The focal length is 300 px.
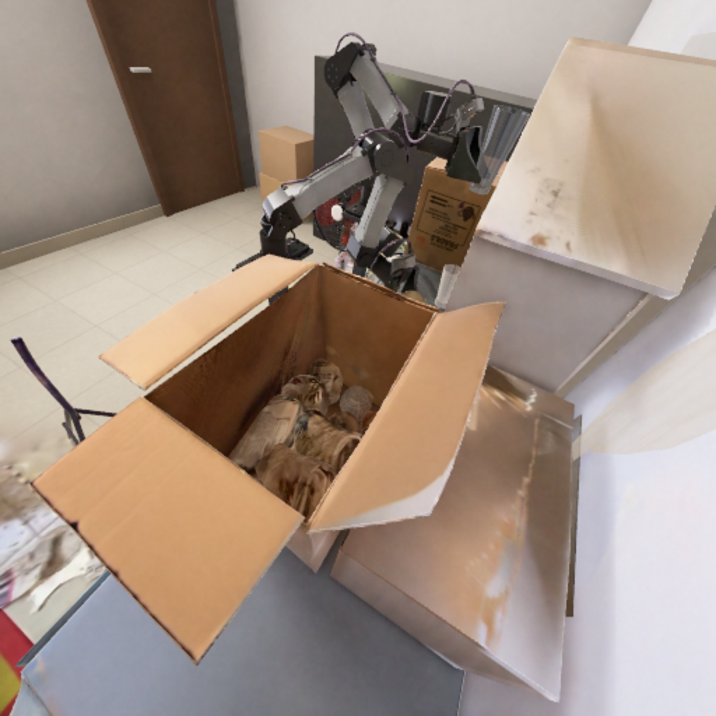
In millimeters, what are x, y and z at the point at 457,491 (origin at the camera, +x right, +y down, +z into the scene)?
(125, 166, 373)

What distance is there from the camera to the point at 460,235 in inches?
42.68

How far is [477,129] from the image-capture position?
0.77m

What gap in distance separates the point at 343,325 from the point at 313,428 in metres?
0.22

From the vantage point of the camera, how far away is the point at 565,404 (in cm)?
47.9

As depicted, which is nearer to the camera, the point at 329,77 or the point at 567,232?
the point at 567,232

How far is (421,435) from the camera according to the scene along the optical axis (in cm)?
29.5

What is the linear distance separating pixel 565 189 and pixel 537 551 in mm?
429

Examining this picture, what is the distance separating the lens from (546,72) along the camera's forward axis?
1.76 meters

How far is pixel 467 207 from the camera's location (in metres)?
1.02

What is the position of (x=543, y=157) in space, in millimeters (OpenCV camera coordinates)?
(234, -254, 378)

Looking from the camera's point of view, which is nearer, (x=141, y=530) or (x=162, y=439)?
(x=141, y=530)

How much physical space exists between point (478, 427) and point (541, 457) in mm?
90

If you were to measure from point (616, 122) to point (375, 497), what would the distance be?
0.52 m

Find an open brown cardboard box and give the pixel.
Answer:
[207,527]

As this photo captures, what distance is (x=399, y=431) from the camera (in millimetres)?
309

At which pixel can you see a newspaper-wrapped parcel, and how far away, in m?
(273, 417), 0.555 m

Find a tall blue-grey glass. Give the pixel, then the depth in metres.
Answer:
(497, 154), 0.720 metres

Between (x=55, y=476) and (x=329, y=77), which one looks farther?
(x=329, y=77)

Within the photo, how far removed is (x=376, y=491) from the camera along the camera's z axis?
26.9 cm
